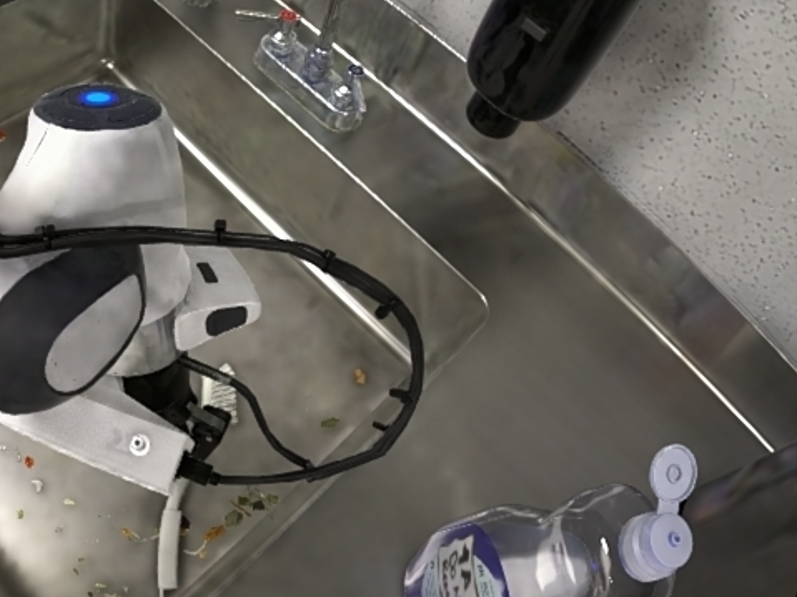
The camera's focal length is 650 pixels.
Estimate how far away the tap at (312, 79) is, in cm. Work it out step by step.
Physical span ≈ 6.3 cm
Endpoints: (295, 99), (334, 55)
Apparent span = sqrt((334 - 295)^2 + (99 - 55)^2) = 59 px
Depth = focal length * physical span / apparent span = 650 * 6.3 / 59 = 69.4 cm
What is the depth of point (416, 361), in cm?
36.5
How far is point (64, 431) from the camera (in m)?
0.359
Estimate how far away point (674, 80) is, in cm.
51.5
